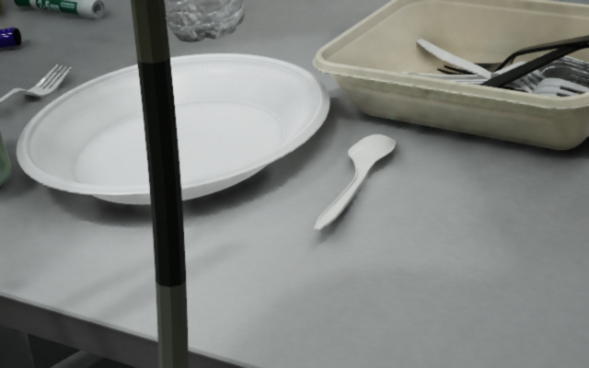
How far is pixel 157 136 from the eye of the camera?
0.592ft

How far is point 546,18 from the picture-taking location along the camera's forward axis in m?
0.891

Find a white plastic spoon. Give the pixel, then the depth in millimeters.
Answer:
(365, 155), 810 millimeters

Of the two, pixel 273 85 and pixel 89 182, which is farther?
pixel 273 85

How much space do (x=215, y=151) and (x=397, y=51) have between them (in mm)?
168

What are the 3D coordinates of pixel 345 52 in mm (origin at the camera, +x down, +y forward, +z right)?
(-96, 893, 38)

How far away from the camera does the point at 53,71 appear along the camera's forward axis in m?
1.042

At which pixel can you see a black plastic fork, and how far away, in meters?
(553, 46), 0.841 meters

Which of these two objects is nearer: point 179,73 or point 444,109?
point 444,109

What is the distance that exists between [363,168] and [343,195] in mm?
34

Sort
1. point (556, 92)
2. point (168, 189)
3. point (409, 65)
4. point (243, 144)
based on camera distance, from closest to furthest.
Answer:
point (168, 189)
point (556, 92)
point (243, 144)
point (409, 65)

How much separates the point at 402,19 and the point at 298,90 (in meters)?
0.111

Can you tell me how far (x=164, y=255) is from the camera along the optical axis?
0.188 metres

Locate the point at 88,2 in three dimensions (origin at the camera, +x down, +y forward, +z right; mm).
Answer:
(-173, 1158, -196)

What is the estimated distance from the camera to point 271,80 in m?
0.924

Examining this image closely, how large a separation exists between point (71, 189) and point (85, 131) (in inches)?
5.33

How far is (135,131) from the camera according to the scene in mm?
920

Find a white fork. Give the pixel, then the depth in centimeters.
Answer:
(44,86), 102.9 centimeters

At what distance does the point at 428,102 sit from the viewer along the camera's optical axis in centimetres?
82.4

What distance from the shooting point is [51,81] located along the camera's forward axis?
103.5 centimetres
